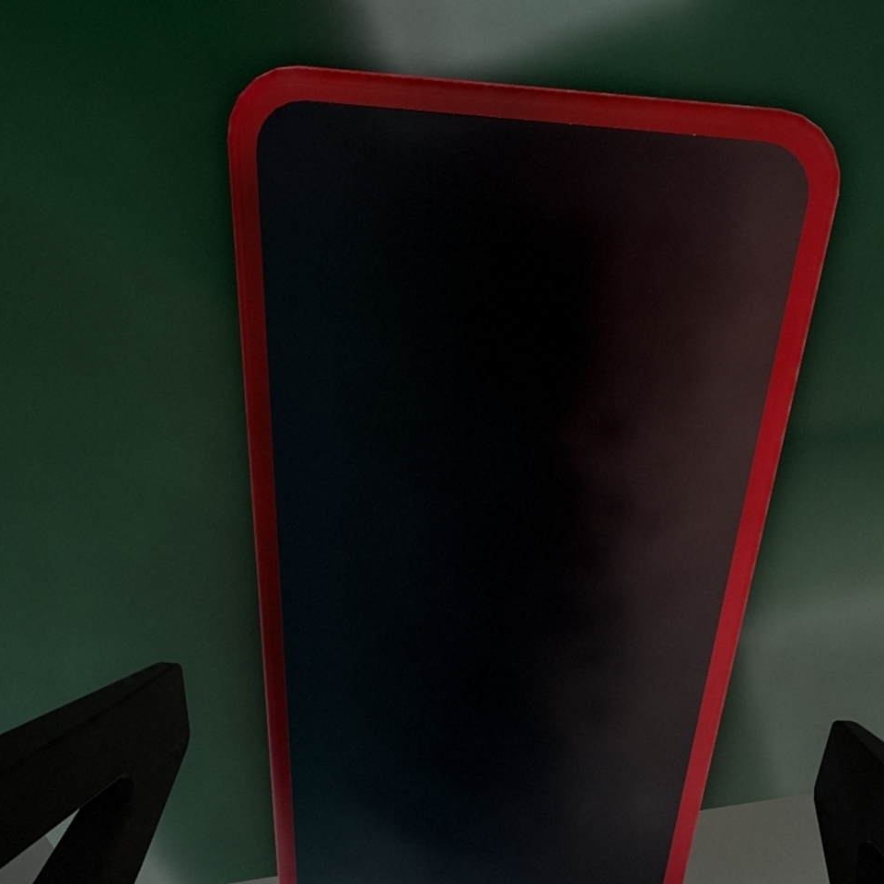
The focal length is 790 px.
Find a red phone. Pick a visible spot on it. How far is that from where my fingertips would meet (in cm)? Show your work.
Where the fingertips would meet: pixel (503, 726), depth ~ 11.0 cm
Red phone: pixel (499, 578), depth ~ 13.0 cm
Forward = object depth - fingertip depth = 13.0 - 11.0 = 2.0 cm
Right of the fingertips ~ -0.1 cm
Down from the fingertips ~ -1.7 cm
Straight-line distance = sqrt(forward**2 + right**2 + down**2) = sqrt(2.0**2 + (-0.1)**2 + (-1.7)**2) = 2.6 cm
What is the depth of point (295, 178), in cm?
10.6
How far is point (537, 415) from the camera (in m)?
0.12
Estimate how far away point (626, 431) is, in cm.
11.9
